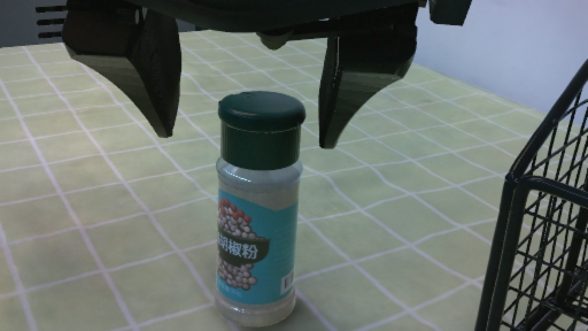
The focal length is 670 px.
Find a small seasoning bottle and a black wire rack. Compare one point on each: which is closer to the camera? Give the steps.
Small seasoning bottle: pixel (260, 264), depth: about 28.6 cm
Black wire rack: pixel (518, 186), depth: about 17.9 cm
Compare the depths: 17.9 < 28.6
Closer to the camera: black wire rack
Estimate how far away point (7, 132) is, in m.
0.489
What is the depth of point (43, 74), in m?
0.619
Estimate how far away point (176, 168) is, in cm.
44.8
